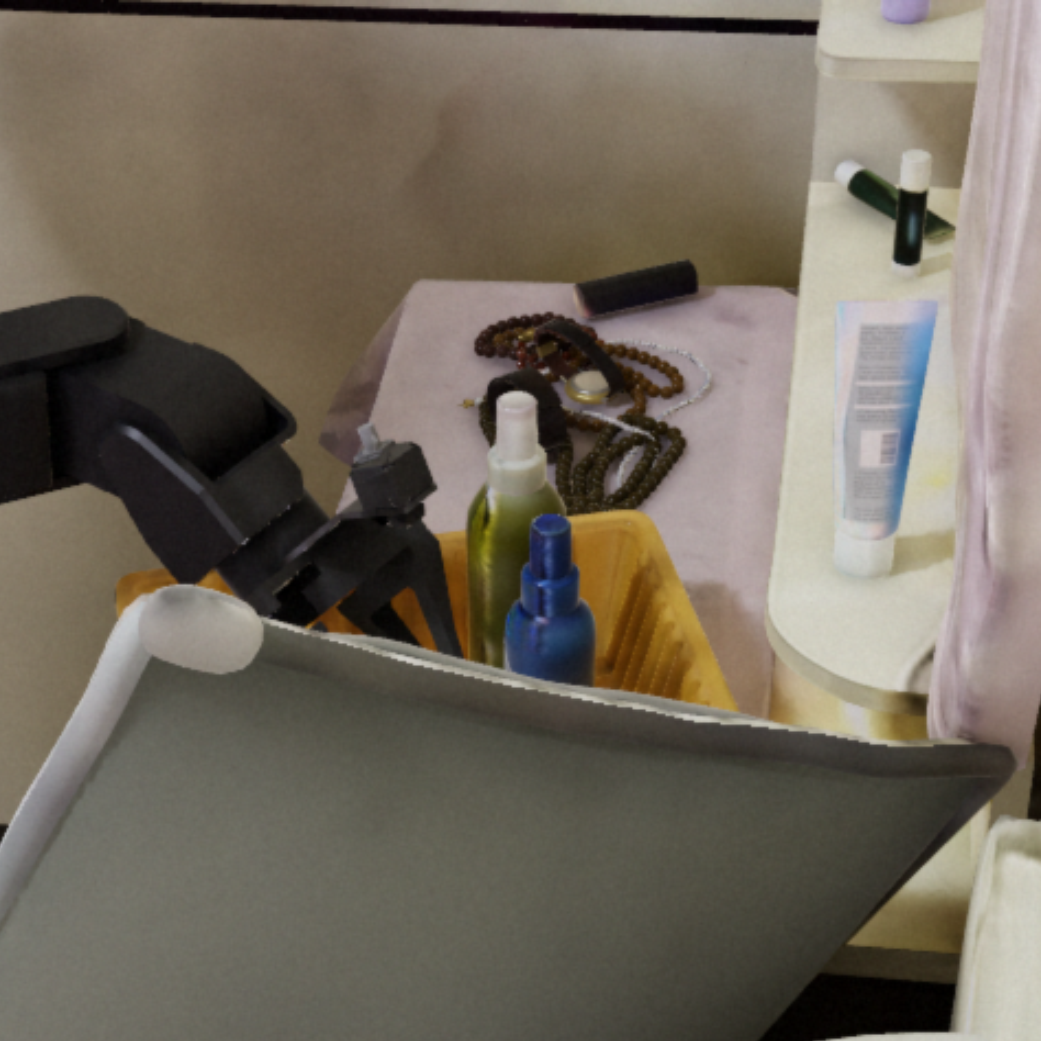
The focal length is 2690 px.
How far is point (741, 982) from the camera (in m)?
1.10
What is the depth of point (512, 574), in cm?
125.2
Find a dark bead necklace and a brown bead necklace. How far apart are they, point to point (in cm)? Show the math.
Dark bead necklace: at (624, 499), depth ≈ 147.4 cm
Brown bead necklace: at (675, 376), depth ≈ 156.9 cm
Offset across the image ≈ 8.7 cm
Depth offset = 156.9 - 147.4 = 9.5 cm
Total distance = sqrt(offset across the image^2 + depth offset^2) = sqrt(8.7^2 + 9.5^2) = 12.9 cm
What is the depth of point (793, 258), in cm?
184.8
